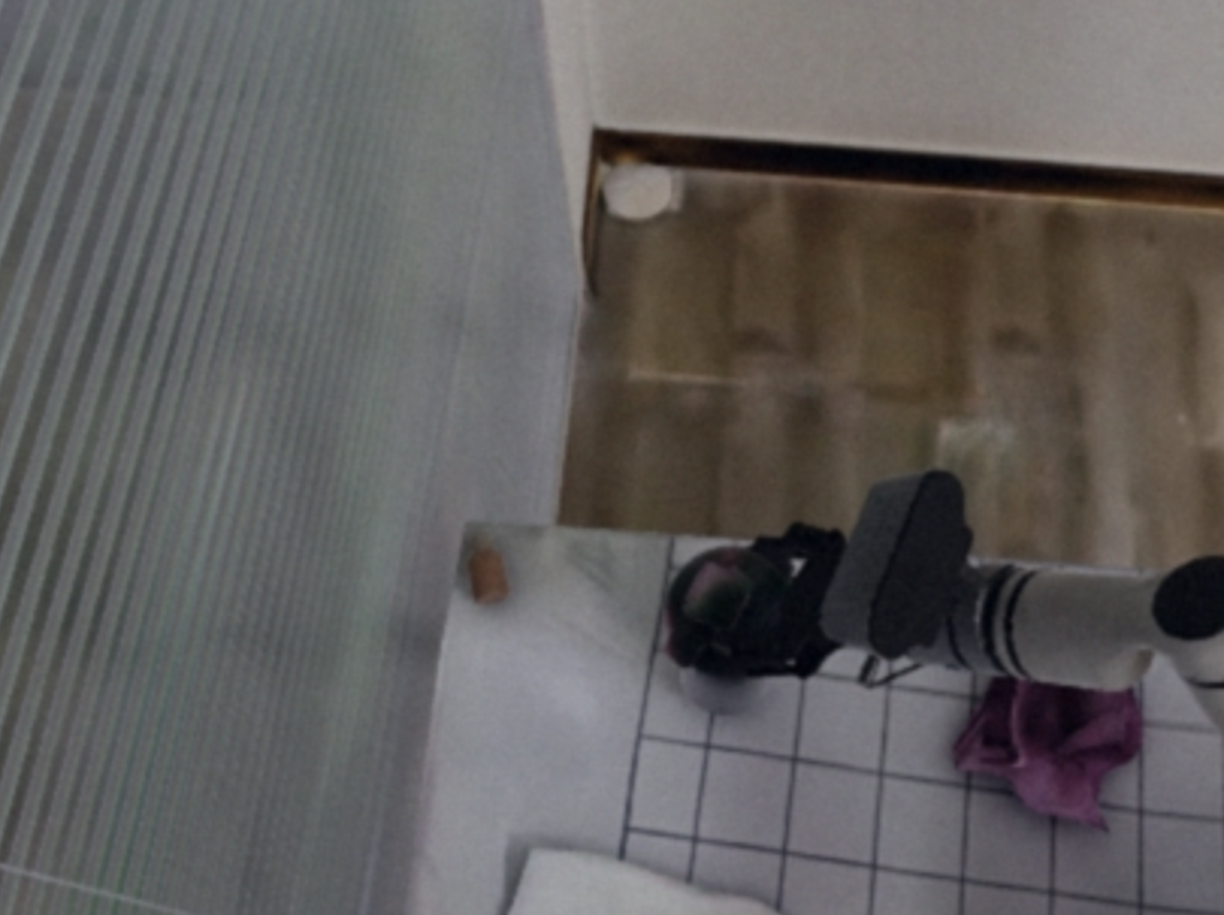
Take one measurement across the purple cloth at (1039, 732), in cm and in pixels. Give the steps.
Physical size ~ 12.2 cm
Opposite edges: (976, 708), (1122, 763)
Size in pixels = sqrt((1122 - 976)**2 + (763 - 708)**2) = 156 px
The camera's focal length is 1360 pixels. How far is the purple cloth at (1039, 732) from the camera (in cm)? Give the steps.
Distance = focal length * physical size / size in pixels = 1360 * 12.2 / 156 = 106.4 cm
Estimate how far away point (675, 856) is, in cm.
101.8
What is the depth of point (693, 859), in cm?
101.8
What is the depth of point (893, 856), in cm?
102.9
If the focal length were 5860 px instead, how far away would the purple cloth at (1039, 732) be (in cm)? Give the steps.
Distance = focal length * physical size / size in pixels = 5860 * 12.2 / 156 = 458.3 cm
